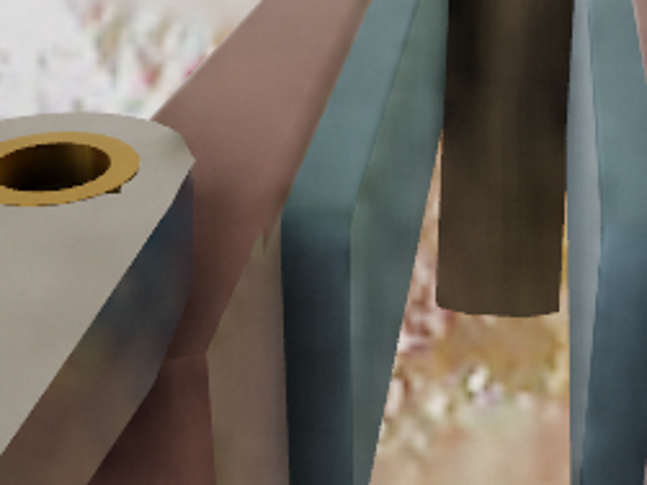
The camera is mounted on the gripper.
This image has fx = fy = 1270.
Input: Find the distance between pixel <532, 1> and pixel <509, 210>. Measure in inches. Digits only.
Output: 0.7
Input: what's the real distance pixel <186, 171> to pixel <524, 3>
Measure in inches. Digits only.
Output: 2.5
Input: How far is pixel <186, 171> from where the picture was taken, in inches? Digits only.
Output: 1.8
Input: For pixel <143, 65> and pixel <532, 1>, whose distance to the camera is larger?
Output: pixel <143, 65>
